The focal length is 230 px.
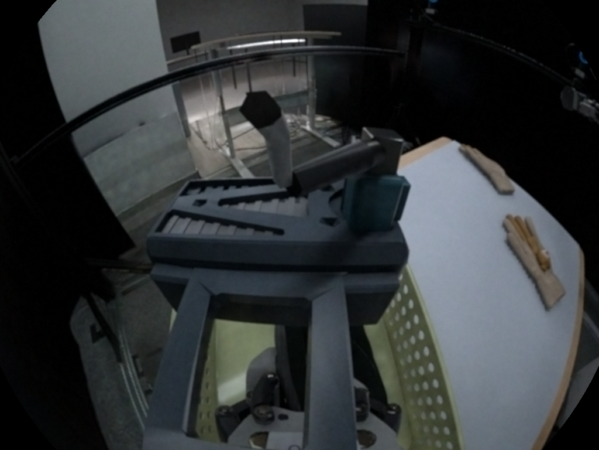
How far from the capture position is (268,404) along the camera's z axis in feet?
0.268

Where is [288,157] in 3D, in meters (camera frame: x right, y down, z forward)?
(-0.001, -0.007, 0.023)

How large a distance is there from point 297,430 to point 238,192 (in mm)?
97

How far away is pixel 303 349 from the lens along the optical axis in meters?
0.122

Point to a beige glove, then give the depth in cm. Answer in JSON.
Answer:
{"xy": [520, 235], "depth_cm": 28.5}

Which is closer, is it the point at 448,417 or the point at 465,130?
the point at 448,417

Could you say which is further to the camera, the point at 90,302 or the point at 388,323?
the point at 90,302

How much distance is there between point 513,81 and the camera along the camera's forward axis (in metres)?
0.626

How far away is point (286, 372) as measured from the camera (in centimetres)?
11.3

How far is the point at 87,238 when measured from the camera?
0.689 metres

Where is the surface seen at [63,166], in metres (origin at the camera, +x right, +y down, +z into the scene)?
(-0.835, -0.208, 0.475)

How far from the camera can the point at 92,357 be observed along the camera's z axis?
633 millimetres

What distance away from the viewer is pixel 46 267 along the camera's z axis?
0.515m

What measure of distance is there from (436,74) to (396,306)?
146.2cm

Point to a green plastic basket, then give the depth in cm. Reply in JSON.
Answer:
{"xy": [399, 386], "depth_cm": 17.5}

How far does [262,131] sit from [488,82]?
149.4 centimetres

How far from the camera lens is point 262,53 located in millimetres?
646

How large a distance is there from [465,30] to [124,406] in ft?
7.968

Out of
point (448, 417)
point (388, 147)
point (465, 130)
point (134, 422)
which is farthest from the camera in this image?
point (465, 130)
